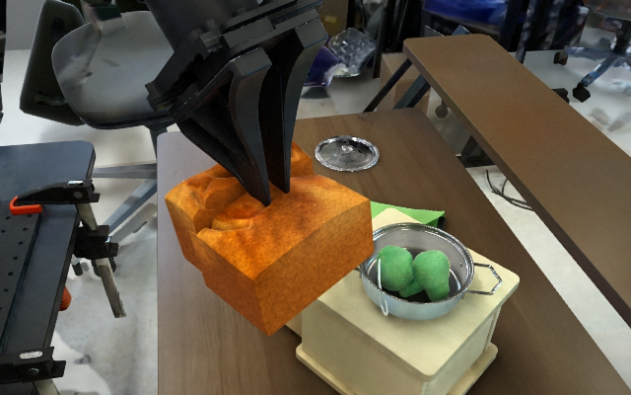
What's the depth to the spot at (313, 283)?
The spot at (313, 283) appears at a camera distance of 0.381 m.
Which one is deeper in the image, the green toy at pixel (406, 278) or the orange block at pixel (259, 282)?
Checking the orange block at pixel (259, 282) against the green toy at pixel (406, 278), the farther from the camera turns out to be the green toy.
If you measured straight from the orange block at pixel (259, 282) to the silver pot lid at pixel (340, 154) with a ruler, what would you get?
Taking depth into account, the orange block at pixel (259, 282) and the silver pot lid at pixel (340, 154) are 0.540 m apart.
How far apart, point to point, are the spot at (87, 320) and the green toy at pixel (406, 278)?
Straight-line distance, the spot at (87, 320) to the green toy at pixel (406, 278): 1.273 m.
